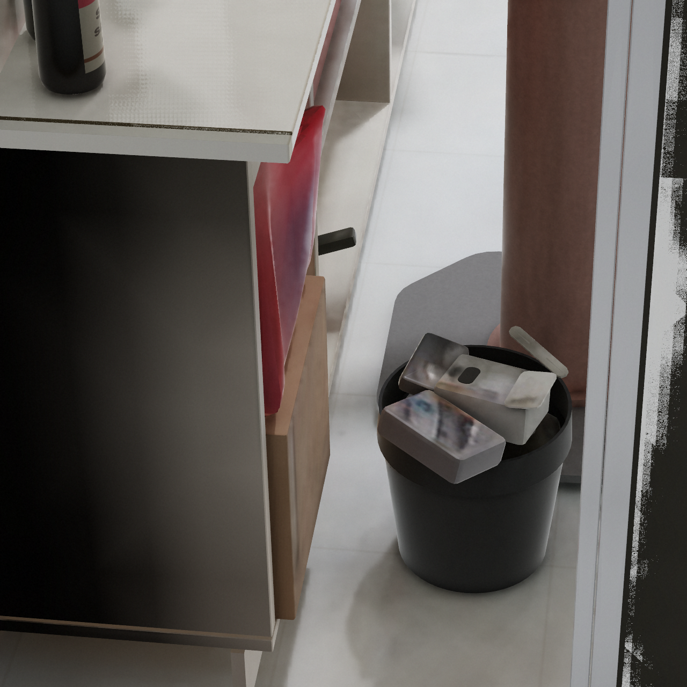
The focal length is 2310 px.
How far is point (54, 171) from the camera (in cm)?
218.6
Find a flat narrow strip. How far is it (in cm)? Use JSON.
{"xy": [562, 370], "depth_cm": 265.8}
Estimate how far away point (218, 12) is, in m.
2.314
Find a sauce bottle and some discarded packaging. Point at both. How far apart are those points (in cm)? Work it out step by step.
Sauce bottle: at (77, 42), depth ≈ 215.1 cm
Discarded packaging: at (418, 426), depth ≈ 253.2 cm
Offset across the image ≈ 49.6 cm
Depth offset = 253.2 − 215.1 = 38.1 cm
Distance = √(offset across the image² + depth offset²) = √(49.6² + 38.1²) = 62.5 cm
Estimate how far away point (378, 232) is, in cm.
334.4
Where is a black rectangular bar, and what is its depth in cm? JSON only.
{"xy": [326, 247], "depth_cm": 294.6}
